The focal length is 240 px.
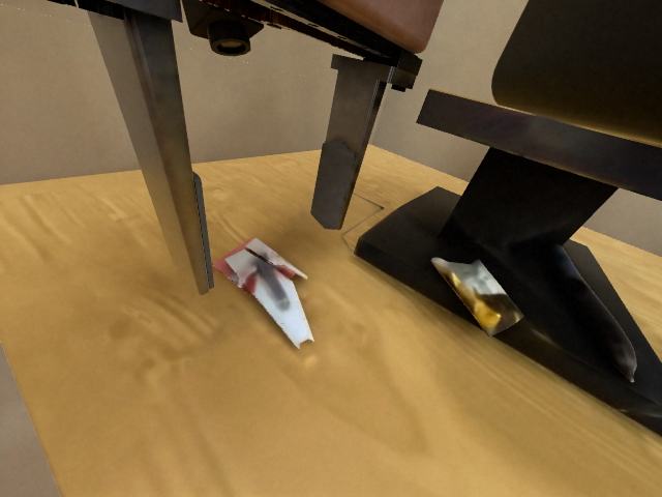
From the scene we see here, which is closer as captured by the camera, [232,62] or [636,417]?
[636,417]

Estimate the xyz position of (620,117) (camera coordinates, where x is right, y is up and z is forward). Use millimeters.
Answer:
(118, 53, 96)

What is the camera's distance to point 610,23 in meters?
0.097

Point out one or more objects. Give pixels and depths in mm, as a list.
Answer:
- crumpled wrapper (495,304): 132 mm

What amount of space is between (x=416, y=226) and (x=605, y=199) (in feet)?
0.543

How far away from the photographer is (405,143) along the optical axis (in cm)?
54.9

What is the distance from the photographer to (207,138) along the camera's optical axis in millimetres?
271

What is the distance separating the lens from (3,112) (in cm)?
15.8

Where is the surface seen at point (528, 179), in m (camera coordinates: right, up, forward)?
(0.154, 0.054, 0.184)

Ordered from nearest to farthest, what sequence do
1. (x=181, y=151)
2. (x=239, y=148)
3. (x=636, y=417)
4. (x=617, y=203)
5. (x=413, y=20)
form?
(x=181, y=151)
(x=413, y=20)
(x=636, y=417)
(x=239, y=148)
(x=617, y=203)

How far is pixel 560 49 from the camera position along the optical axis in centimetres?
11.8

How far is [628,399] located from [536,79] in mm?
177

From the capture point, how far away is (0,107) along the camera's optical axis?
156mm

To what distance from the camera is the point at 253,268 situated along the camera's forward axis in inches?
5.55

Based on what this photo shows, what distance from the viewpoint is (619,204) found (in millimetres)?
391

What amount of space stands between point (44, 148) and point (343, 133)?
0.230m

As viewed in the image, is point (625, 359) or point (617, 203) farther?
point (617, 203)

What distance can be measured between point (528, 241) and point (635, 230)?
35.5 cm
